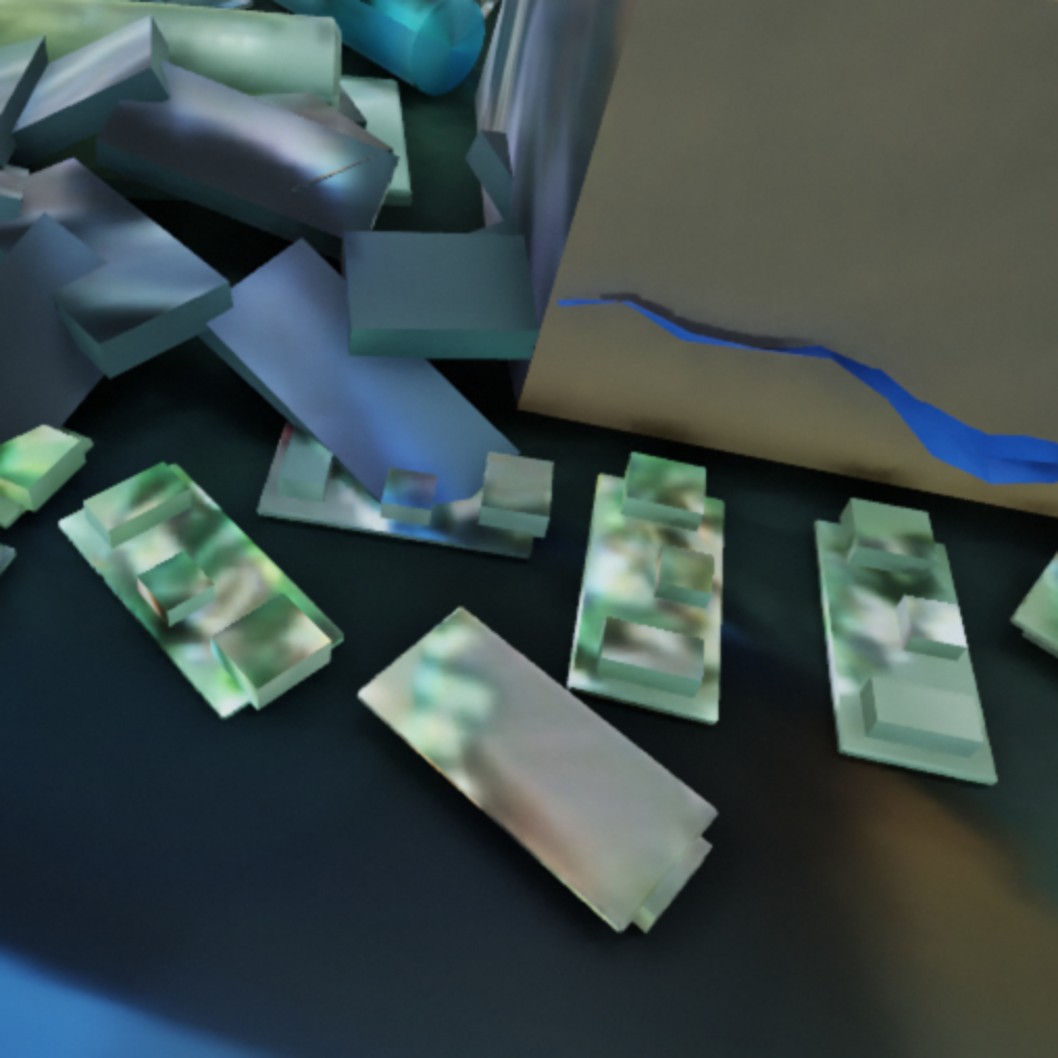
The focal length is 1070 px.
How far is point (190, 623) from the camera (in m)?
0.11
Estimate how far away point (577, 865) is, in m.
0.09
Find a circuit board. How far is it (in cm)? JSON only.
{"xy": [565, 763], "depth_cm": 9.8}
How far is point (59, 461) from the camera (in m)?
0.12
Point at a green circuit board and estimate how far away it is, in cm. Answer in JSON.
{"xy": [211, 565], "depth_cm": 11.4}
